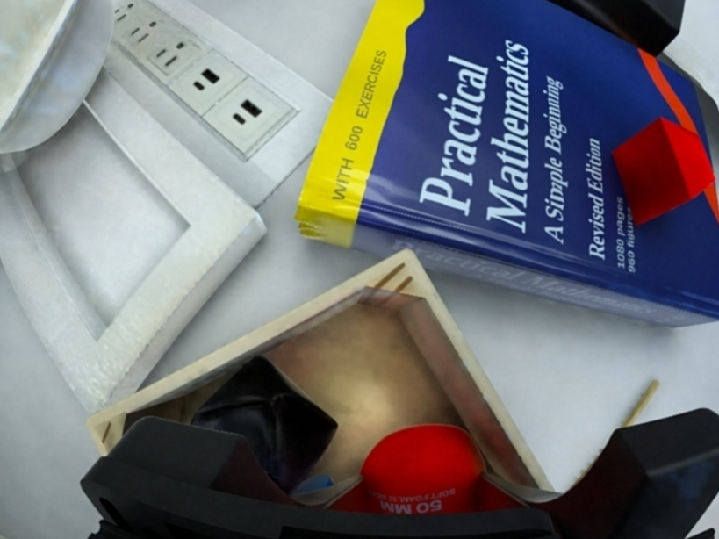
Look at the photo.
How far would my fingertips travel in a straight line to get to the red block @ 672,156?
=> 176mm in a straight line.
how much do i slide the jaws over and up or down so they're lined up on the white bowl @ 38,7
=> Roughly 255mm left and 241mm up.
Say how far the tool tip is from the blue textbook @ 424,134.
=> Roughly 143mm.
Along the approach axis only, how far from the fingertips to the white bowl @ 38,7?
=> Close to 62mm.
